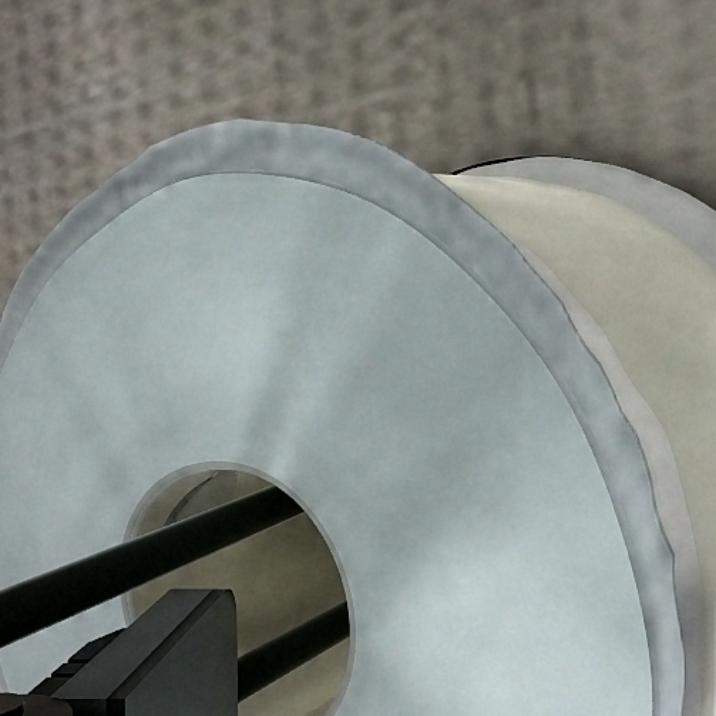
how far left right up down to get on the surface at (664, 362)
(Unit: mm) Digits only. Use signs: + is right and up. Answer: [26, 36]
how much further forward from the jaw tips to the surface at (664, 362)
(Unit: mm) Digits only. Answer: 21
